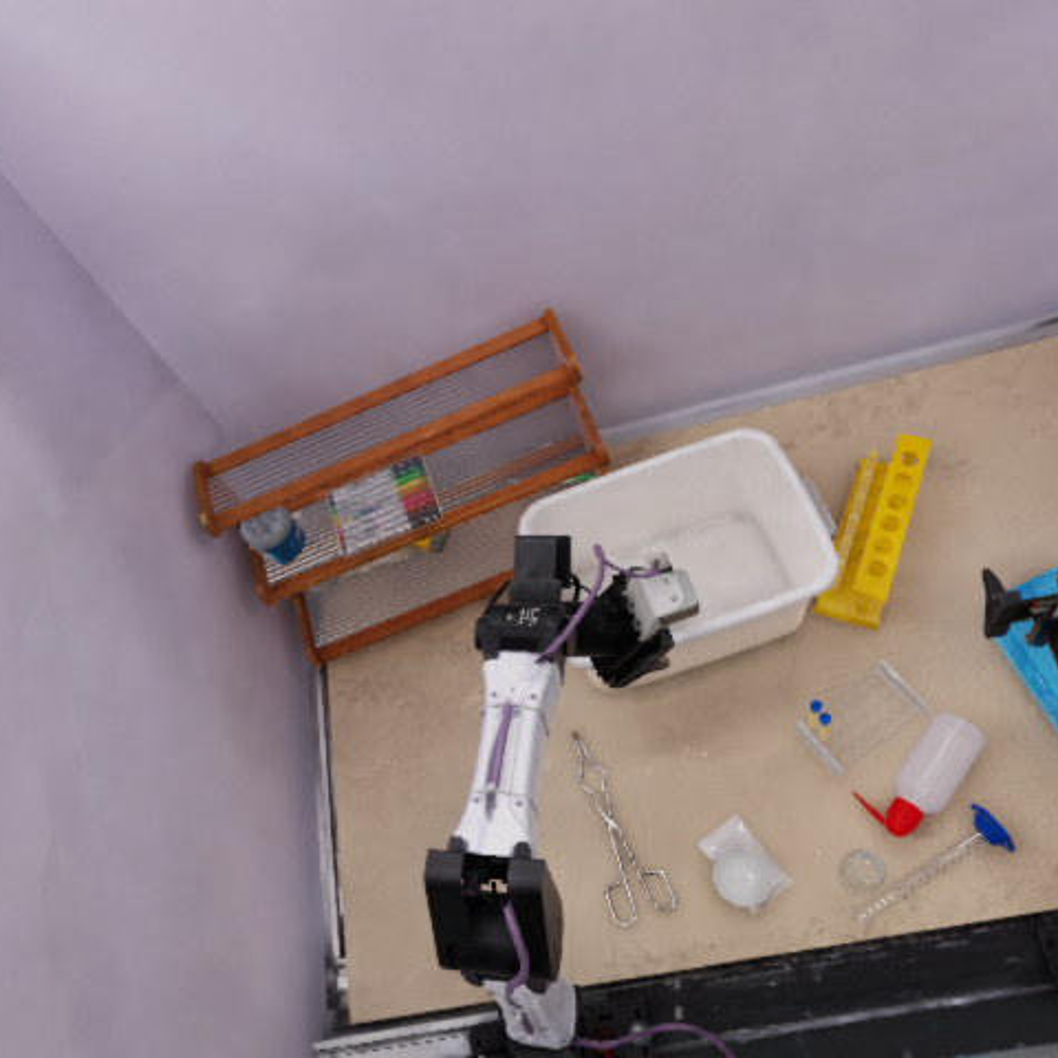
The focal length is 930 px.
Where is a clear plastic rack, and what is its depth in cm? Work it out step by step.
Pixel: (880, 668)
Edges: (815, 751), (908, 684)
Size in pixels = sqrt((908 - 815)^2 + (751 - 684)^2) = 115 px
Physical size ≈ 13.6 cm
Depth = focal length * physical size / size in pixels = 930 * 13.6 / 115 = 110.0 cm
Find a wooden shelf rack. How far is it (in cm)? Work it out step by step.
Pixel: (490, 457)
Edges: (252, 568), (592, 419)
Size in pixels = sqrt((592 - 252)^2 + (568 - 419)^2) = 371 px
Physical size ≈ 49.7 cm
Depth = focal length * physical size / size in pixels = 930 * 49.7 / 371 = 124.6 cm
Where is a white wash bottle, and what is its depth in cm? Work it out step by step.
Pixel: (942, 761)
Edges: (912, 802), (967, 720)
Size in pixels = sqrt((967 - 912)^2 + (802 - 720)^2) = 99 px
Physical size ≈ 11.1 cm
Depth = focal length * physical size / size in pixels = 930 * 11.1 / 99 = 104.3 cm
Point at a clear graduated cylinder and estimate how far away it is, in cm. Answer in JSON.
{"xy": [953, 858], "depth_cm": 100.1}
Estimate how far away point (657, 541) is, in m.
1.28
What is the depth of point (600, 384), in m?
1.31
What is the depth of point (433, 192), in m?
0.98
